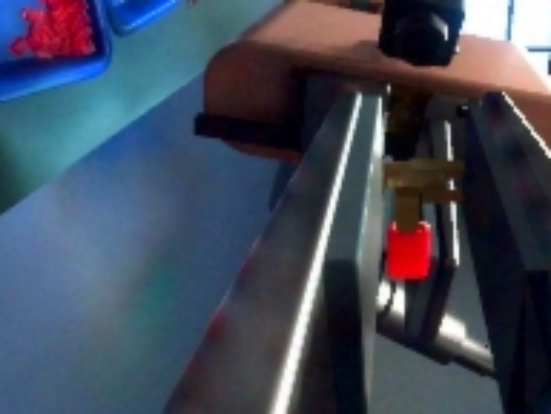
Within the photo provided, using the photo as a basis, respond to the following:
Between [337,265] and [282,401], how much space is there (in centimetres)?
1.3

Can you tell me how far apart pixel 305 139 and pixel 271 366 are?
13.4 centimetres

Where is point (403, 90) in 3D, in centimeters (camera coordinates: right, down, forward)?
(4.5, -4.0, 15.0)

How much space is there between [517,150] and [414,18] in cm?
9.2

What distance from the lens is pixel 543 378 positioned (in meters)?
0.038

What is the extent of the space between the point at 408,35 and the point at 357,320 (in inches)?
4.46

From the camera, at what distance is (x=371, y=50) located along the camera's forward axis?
168 mm

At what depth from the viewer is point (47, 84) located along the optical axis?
375mm

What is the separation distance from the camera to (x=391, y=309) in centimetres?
56.5

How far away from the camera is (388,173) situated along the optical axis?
8.1 centimetres

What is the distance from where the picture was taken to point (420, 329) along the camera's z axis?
0.099 metres

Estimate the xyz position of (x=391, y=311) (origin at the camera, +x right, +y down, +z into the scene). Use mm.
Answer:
(150, 124, 565)

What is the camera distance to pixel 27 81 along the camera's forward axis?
360 mm

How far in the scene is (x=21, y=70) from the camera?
371mm
